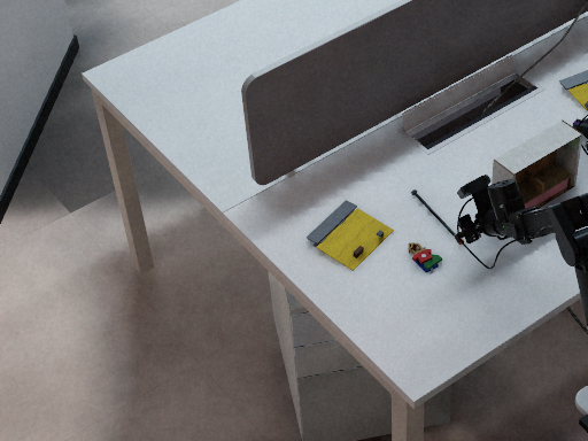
- Less than 3.7 feet between the lens and the box at (x=546, y=142)? Write 1 for yes and 0 for no.
- 0
- Guess how far the cable hatch lid at (x=436, y=108) is from the lens. No need to be exact.
- I'd say 10 feet.
- Check whether the point at (x=225, y=247) lies at a greater depth than the point at (x=425, y=170). Write 1 for yes and 0 for no.
- 1
- Does the camera see the point at (x=415, y=386) at a greater distance than the point at (x=76, y=405)? Write 1 for yes and 0 for no.
- 0
- Now find how far the point at (x=169, y=155) is from the cable hatch lid at (x=436, y=108). No need to be exact.
- Approximately 2 feet.
- distance from camera to the yellow door at (x=332, y=239)? No need to be exact.
- Looks like 9 feet.
- distance camera the point at (x=453, y=254)
No need to be exact.
- 9 feet.
